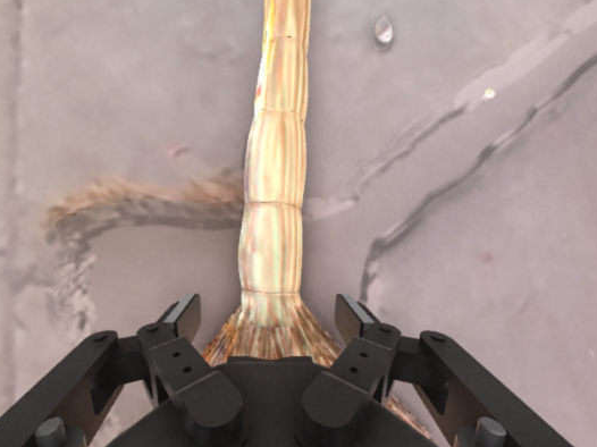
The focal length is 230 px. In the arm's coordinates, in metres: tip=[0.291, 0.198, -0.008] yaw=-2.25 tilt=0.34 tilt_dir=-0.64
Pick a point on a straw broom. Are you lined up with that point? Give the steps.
Straw broom: pixel (269, 225)
Going straight down, the gripper lands at: (267, 301)
Offset right in the picture: about 0.002 m
Offset up in the picture: about 0.052 m
Picture right, in the arm's axes = (cos(yaw), sin(yaw)) = (cos(-2.25), sin(-2.25)) = (-0.628, -0.778)
Picture up, in the arm's axes = (-sin(yaw), cos(yaw)) = (0.778, -0.628)
Move = offset right * picture right + offset up * picture up = 0.002 * (-0.628, -0.778) + 0.052 * (0.778, -0.628) = (0.039, -0.034) m
Target = tip + move = (0.291, 0.198) + (0.039, -0.034) = (0.330, 0.164) m
Distance to move = sqrt(0.039^2 + (-0.034)^2) = 0.052 m
Lined up (within 0.02 m)? 0.052 >= 0.02, so no
